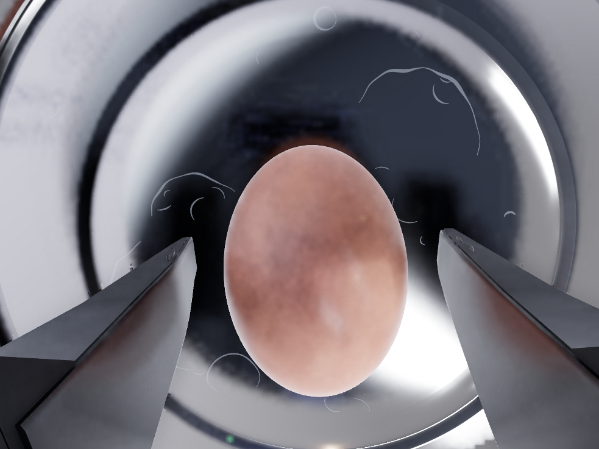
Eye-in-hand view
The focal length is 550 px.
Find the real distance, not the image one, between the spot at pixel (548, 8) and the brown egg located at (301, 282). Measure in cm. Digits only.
9.4
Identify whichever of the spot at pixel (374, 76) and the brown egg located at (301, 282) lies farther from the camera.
spot at pixel (374, 76)
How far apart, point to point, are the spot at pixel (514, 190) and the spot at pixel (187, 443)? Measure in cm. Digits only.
11.7
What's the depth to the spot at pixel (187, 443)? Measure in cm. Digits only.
16.0
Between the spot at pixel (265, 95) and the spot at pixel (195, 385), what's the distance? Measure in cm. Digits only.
8.3
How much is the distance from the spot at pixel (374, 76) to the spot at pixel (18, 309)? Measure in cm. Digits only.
11.5
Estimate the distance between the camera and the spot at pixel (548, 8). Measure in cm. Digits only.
13.5
